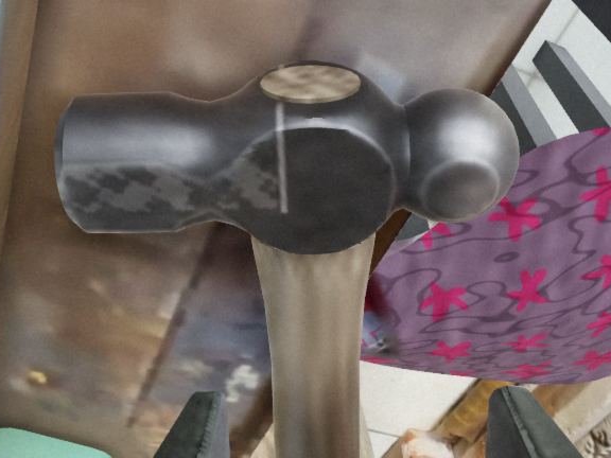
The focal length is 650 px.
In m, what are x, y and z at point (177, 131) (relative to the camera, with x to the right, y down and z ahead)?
(-0.018, -0.013, 0.090)

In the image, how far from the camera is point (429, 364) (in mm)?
678

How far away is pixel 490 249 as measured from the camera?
1.875ft

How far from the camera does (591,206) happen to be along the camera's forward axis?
54.5 cm

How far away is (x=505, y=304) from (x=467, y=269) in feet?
0.16

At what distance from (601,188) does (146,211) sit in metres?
0.52

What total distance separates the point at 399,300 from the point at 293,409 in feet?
1.58

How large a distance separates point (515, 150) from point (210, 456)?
0.06 m

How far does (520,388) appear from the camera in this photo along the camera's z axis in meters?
0.10

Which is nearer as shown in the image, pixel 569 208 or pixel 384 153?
pixel 384 153

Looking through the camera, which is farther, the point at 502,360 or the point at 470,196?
the point at 502,360

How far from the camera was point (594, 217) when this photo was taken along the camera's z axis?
550 millimetres

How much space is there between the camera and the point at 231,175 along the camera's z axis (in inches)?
3.52

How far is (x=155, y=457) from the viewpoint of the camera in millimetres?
86

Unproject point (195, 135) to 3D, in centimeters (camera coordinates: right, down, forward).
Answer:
(-1.5, -1.3, 9.0)

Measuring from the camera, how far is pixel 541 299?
586 mm

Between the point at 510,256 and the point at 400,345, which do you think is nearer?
the point at 510,256
